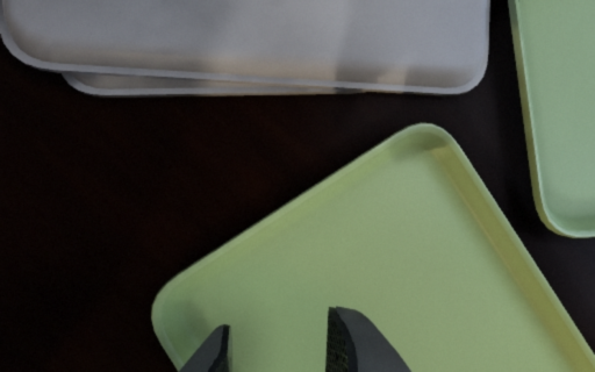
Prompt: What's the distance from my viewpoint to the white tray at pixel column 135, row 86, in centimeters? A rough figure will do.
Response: I'd say 17 centimeters.

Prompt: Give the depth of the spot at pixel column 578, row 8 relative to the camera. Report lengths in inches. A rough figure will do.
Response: The camera is 7 inches from the spot at pixel column 578, row 8.

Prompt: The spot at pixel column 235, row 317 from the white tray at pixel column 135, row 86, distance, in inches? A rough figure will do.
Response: 6 inches or so.

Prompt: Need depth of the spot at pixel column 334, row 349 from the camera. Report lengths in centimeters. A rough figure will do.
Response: I'd estimate 8 centimeters.

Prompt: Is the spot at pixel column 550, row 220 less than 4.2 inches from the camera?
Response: Nope

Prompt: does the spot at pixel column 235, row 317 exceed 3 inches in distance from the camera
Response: Yep

